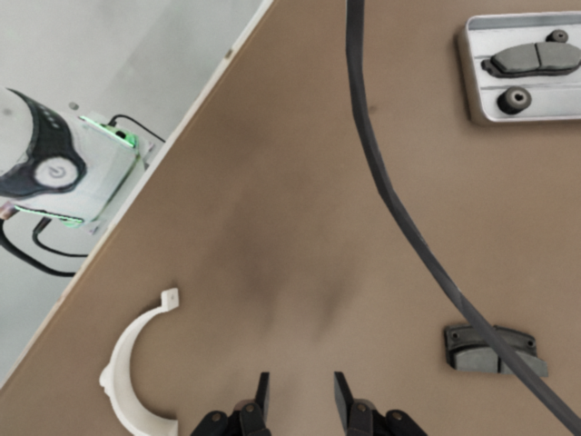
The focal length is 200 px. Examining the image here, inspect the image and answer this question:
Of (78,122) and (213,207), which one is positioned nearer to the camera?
(213,207)

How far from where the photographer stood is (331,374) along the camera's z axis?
0.214 m

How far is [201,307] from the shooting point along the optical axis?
0.750 ft

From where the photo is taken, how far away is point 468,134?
25.0cm

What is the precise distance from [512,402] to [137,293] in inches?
16.17

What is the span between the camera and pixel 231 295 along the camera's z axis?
230mm

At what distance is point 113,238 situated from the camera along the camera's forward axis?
24.4 centimetres

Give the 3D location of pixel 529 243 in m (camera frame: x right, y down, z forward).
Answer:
(0.268, 0.029, 0.228)

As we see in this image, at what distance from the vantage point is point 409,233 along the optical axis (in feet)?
0.253

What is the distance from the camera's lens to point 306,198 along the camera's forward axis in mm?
244

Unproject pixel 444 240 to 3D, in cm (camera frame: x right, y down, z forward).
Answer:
(17.4, 2.5, 23.0)

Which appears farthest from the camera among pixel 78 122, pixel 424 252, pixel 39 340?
pixel 78 122

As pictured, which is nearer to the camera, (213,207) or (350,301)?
(350,301)

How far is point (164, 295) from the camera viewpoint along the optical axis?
21.2 cm

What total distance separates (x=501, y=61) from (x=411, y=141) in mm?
138

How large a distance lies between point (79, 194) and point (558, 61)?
2.046ft

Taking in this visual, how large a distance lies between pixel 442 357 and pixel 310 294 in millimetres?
150
